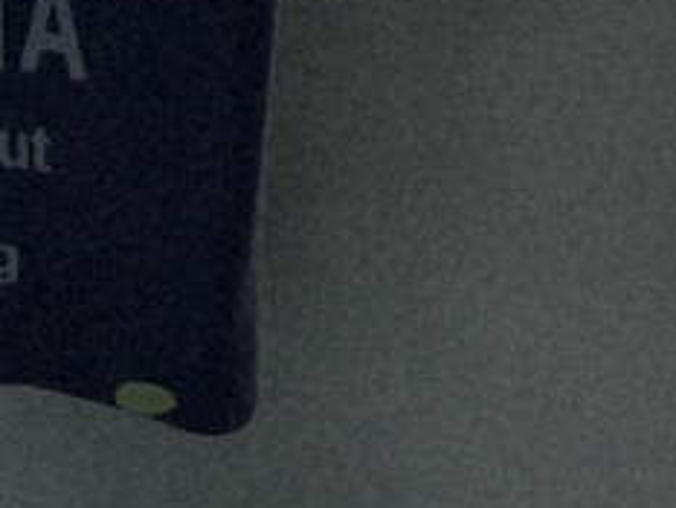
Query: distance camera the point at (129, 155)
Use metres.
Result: around 0.190 metres
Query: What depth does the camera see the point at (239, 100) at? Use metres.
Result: around 0.185 metres
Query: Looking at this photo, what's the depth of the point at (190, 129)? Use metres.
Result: around 0.187 metres
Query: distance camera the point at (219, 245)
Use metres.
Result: around 0.195 metres
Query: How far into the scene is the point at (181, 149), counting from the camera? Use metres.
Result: around 0.188 metres
